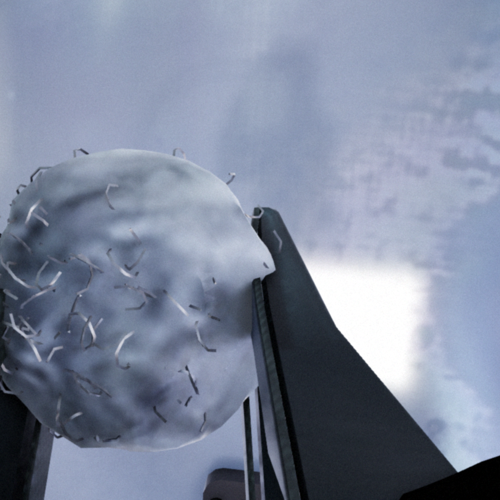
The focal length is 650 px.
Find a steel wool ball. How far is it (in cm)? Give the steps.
Position in the image: (157, 271)
Endpoints: (130, 149), (132, 451)
Apparent span = √((132 - 130)² + (451 - 149)²) = 302 px
True span ≈ 4.3 cm
Distance = focal length × true span / apparent span = 650 × 4.3 / 302 = 9.3 cm
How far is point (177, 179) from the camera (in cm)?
9.0
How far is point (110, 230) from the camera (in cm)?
8.4
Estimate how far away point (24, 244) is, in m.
0.086
